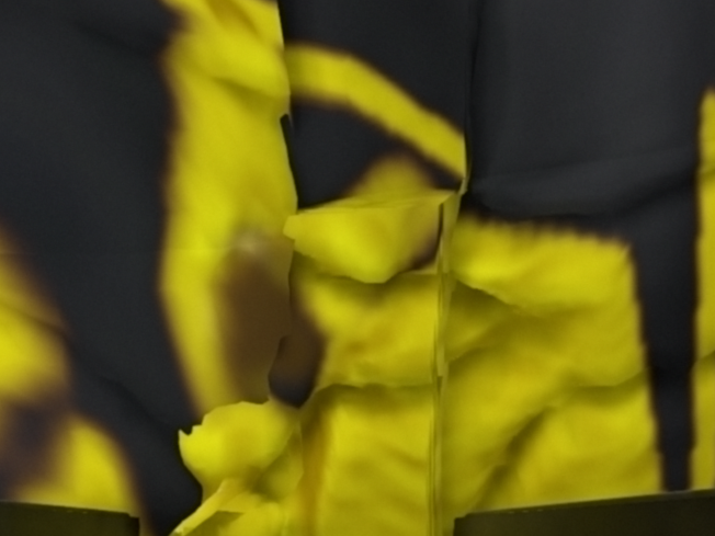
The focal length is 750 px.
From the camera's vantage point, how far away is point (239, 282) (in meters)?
0.077

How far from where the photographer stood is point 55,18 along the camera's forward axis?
0.078 meters

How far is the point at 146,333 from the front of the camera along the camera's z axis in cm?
7.5

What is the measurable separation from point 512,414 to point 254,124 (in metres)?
0.042

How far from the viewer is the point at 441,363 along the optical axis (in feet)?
0.271

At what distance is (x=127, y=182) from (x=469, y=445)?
0.046 metres

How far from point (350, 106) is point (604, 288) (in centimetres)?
3.4

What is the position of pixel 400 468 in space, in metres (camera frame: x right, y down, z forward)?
(0.004, 0.020, 0.075)

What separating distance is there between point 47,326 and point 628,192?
0.216ft

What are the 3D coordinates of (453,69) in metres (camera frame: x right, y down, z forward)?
(0.011, -0.022, 0.086)

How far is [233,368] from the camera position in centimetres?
7.6

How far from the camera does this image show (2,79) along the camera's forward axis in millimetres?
77

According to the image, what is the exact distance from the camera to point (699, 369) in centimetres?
8.9

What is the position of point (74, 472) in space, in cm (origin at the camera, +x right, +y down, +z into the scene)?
(-3.0, 2.1, 7.7)

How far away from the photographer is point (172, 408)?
2.95 inches

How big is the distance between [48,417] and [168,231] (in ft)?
0.076

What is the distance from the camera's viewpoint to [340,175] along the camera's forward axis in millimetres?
83

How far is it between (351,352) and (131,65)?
0.125ft
